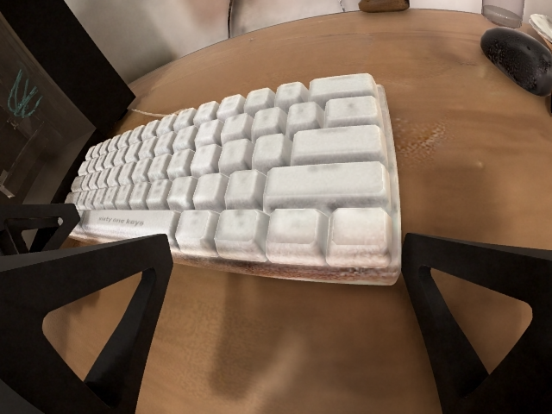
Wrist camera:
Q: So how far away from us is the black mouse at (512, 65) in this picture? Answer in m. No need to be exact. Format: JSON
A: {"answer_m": 0.11}
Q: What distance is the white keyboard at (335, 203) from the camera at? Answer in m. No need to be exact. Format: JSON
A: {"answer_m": 0.09}
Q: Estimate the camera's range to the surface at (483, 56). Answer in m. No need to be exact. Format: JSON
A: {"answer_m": 0.14}
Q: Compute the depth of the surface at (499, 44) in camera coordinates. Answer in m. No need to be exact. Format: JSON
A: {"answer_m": 0.11}
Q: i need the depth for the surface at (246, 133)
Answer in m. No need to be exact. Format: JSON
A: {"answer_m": 0.12}
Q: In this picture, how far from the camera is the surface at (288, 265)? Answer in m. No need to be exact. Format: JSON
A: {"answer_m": 0.10}
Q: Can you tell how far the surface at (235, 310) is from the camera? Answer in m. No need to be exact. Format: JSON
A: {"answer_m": 0.11}
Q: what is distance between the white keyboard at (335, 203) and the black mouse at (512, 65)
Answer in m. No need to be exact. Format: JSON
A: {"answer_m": 0.21}
